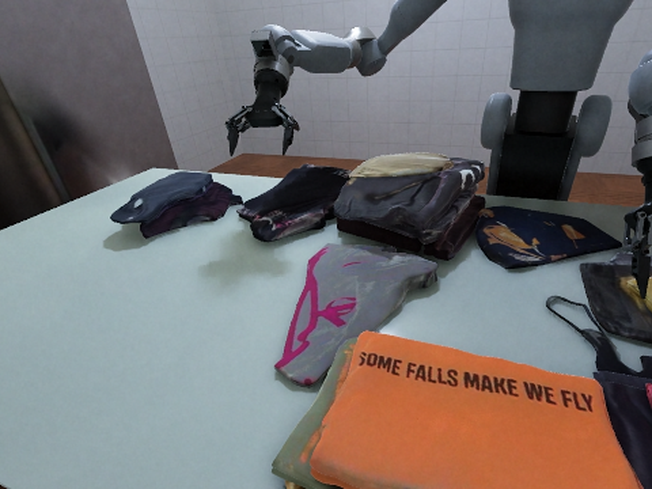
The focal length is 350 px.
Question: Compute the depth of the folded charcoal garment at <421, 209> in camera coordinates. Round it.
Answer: 0.62 m

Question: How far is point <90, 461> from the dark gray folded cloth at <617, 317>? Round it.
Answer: 0.68 m

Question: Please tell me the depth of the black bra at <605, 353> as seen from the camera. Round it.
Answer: 0.43 m

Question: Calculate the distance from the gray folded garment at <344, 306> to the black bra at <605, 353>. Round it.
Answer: 0.36 m

